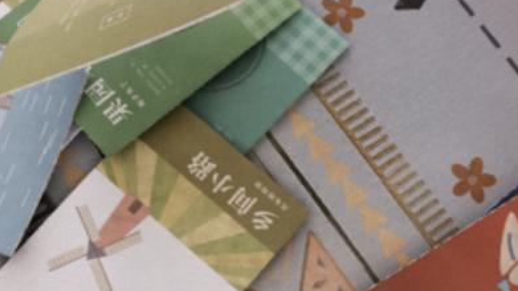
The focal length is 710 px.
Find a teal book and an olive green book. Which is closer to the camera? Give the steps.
Teal book: pixel (252, 83), depth ~ 64.6 cm
Olive green book: pixel (61, 31), depth ~ 48.8 cm
Depths: 48.8 < 64.6
Closer: olive green book
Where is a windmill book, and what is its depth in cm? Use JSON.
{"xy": [133, 250], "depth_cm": 60.3}
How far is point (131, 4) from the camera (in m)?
0.456
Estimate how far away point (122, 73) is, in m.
0.620
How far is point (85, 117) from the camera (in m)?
0.608
